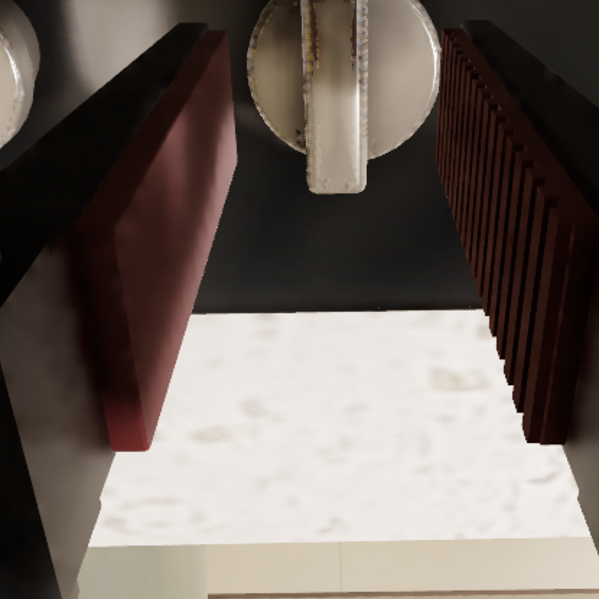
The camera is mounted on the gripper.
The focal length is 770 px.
the surface at (345, 113) further than 6.1 centimetres from cam
(Y/N)

Y

the gas hob knob near (352, 95) further than 11 centimetres from cam
(Y/N)

Y

the surface at (41, 49) further than 8.4 centimetres from cam
(Y/N)

Y

the surface at (580, 419) further than 3 centimetres from cam
(Y/N)

Y

